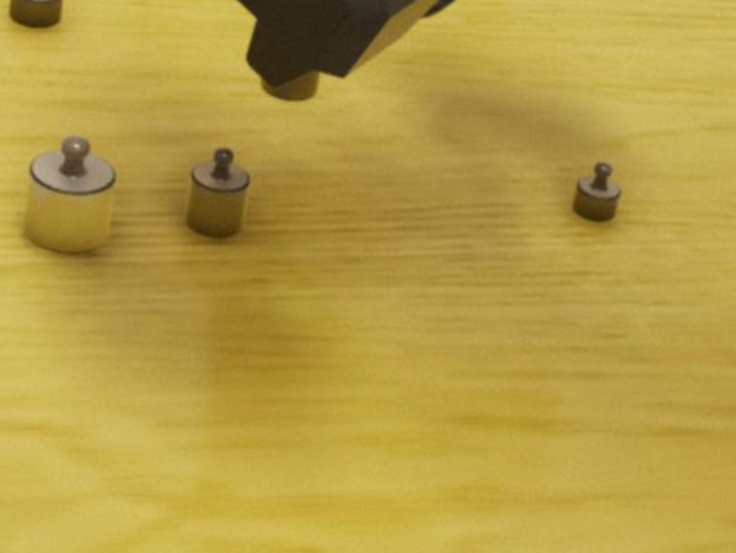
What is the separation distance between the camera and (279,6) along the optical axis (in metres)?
0.49

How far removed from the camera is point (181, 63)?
675 mm

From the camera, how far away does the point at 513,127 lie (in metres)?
0.67

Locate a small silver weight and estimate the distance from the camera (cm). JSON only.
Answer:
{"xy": [601, 205], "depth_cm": 63.4}

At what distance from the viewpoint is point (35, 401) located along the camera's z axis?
0.54 m

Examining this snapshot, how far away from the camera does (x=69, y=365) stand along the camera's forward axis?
54.8 cm

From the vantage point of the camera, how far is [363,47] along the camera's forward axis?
495mm

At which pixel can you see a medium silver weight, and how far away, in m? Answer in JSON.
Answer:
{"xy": [77, 219], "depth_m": 0.580}

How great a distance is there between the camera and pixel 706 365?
0.59 metres

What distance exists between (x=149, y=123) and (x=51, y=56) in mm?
41

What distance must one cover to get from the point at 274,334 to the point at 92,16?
156 mm

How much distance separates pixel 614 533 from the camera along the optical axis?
52.9 cm

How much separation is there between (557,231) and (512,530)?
0.13 meters

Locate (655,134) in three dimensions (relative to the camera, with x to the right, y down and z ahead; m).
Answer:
(0.078, -0.039, 0.682)

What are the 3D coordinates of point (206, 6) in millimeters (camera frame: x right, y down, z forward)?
(-46, -77, 706)
